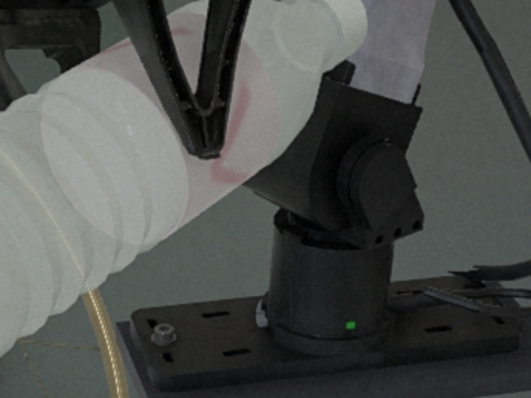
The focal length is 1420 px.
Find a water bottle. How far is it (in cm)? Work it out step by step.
Position in the image: (104, 182)
Edges: (71, 69), (166, 237)
Apparent size = sqrt((166 - 71)**2 + (237 - 69)**2) = 193 px
True size ~ 6.3 cm
Depth = focal length * true size / apparent size = 1420 * 6.3 / 193 = 46.4 cm
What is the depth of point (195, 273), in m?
2.318
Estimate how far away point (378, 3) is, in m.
0.635
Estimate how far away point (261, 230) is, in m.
2.459
